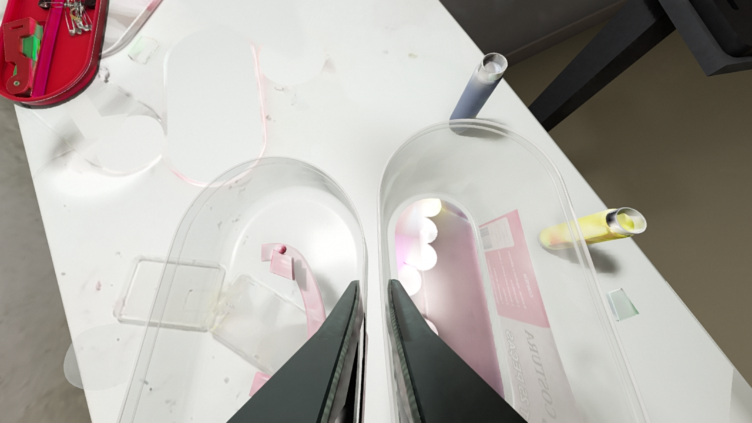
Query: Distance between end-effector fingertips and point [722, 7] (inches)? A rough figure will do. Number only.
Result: 14
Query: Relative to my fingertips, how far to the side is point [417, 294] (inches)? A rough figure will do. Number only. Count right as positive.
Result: 1
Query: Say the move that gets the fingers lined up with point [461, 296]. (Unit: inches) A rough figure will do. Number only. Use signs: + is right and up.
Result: (2, -1)
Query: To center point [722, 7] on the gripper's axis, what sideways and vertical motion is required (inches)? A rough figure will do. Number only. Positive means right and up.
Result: (11, 5)
